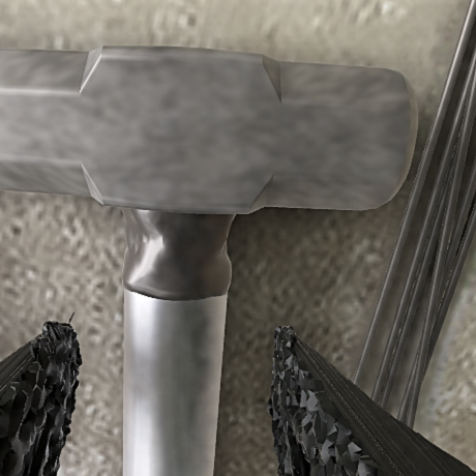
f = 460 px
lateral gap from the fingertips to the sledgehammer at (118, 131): 0.9 cm to the left
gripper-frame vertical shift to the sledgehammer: 4.7 cm up
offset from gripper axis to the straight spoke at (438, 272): 6.4 cm to the right, 0.8 cm up
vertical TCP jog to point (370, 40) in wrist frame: 5.8 cm up
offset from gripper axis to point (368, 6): 4.3 cm to the right, 6.4 cm up
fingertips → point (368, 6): 8.7 cm
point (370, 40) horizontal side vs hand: right
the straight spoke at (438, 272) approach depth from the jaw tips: 1.9 cm
